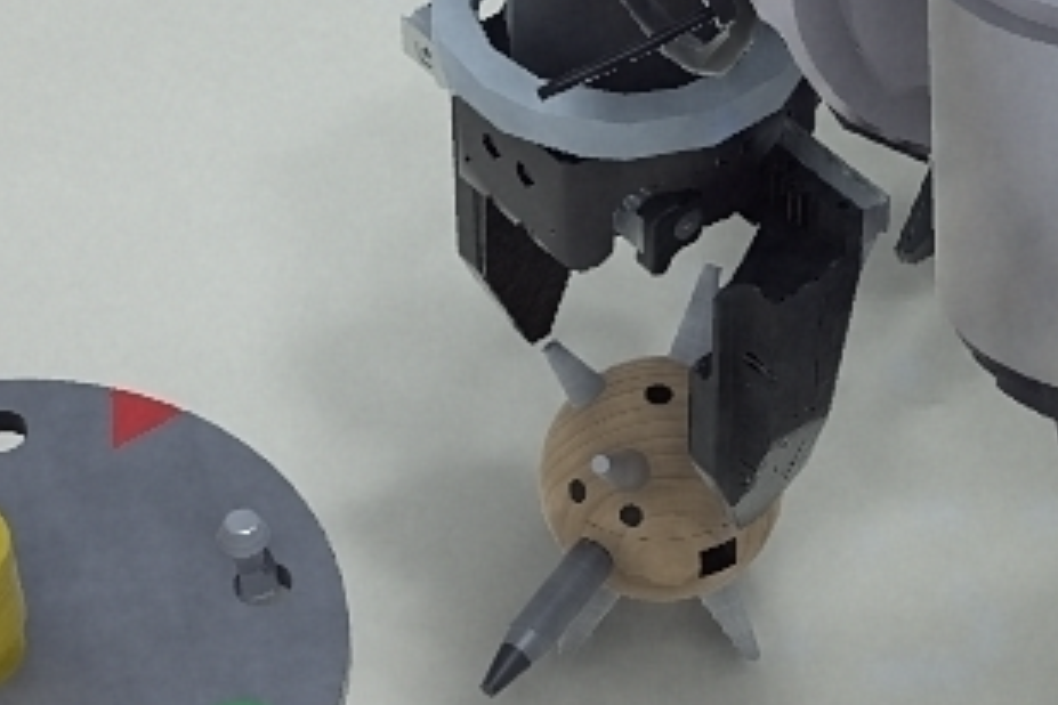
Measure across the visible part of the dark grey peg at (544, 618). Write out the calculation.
Real span ≈ 4.1 cm
Edge pixels: (484, 694), (602, 547)
Apparent span = √((602 − 484)² + (694 − 547)²) = 189 px
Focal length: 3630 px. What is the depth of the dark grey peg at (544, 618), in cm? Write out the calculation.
Distance = focal length × real span ÷ apparent span = 3630 × 4.1 ÷ 189 = 78.7 cm
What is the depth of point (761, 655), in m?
0.777
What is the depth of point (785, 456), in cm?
70.6
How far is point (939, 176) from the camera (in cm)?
47.3
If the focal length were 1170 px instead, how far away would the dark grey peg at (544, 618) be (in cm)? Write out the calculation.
Distance = focal length × real span ÷ apparent span = 1170 × 4.1 ÷ 189 = 25.4 cm
